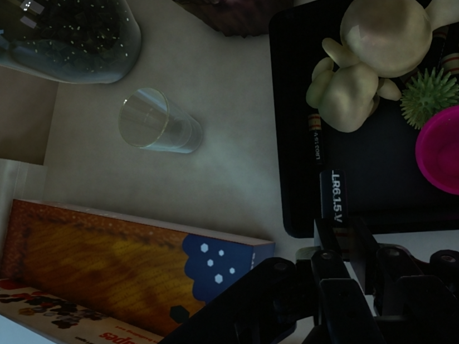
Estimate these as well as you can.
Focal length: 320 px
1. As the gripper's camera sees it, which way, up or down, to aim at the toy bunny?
up
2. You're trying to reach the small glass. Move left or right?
left
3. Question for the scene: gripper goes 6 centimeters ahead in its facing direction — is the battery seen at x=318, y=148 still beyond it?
yes
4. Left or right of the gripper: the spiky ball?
right
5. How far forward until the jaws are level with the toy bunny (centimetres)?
6.0
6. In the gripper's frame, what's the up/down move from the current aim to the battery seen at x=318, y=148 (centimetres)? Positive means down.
-2.7
